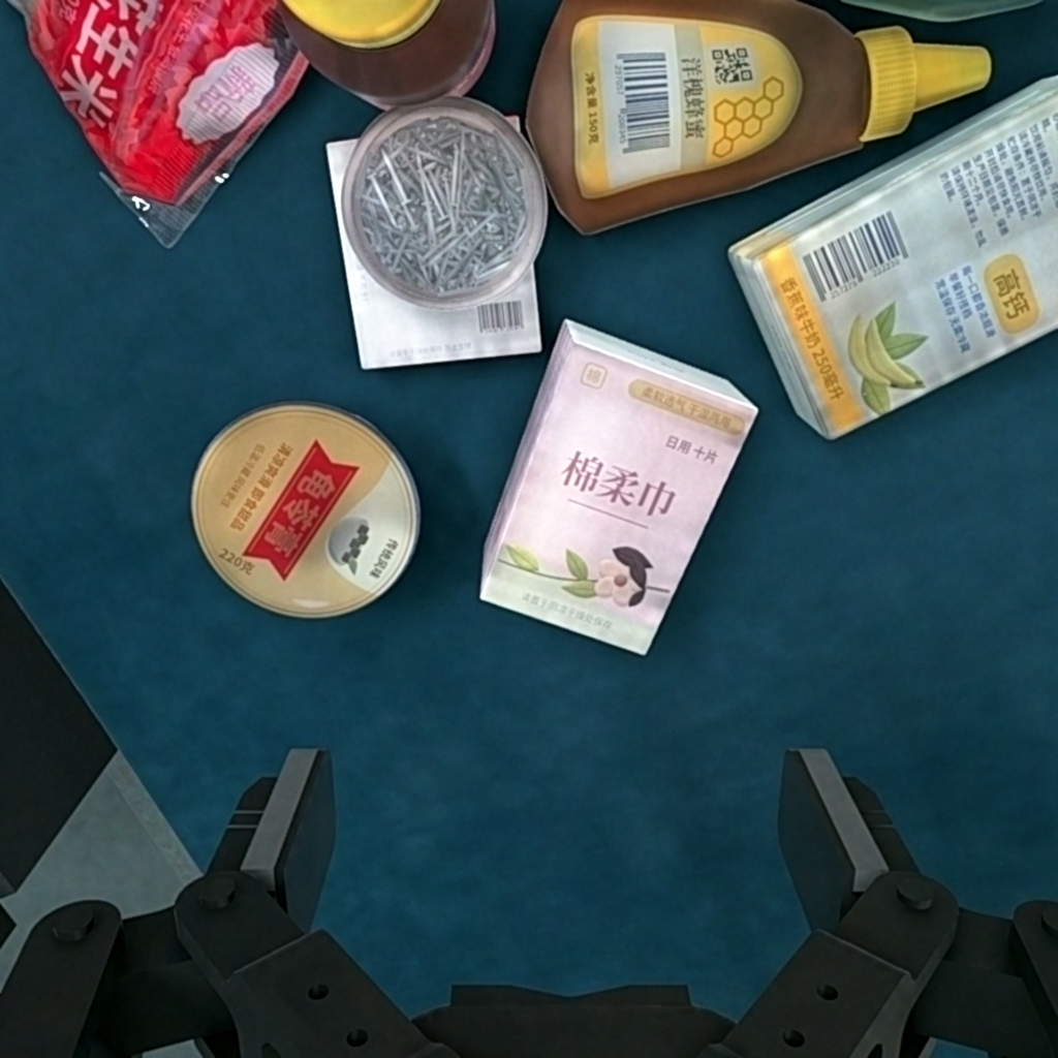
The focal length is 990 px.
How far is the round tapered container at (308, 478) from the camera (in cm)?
33.3
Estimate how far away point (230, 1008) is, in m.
0.13
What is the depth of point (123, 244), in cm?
35.5
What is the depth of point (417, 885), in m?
0.45
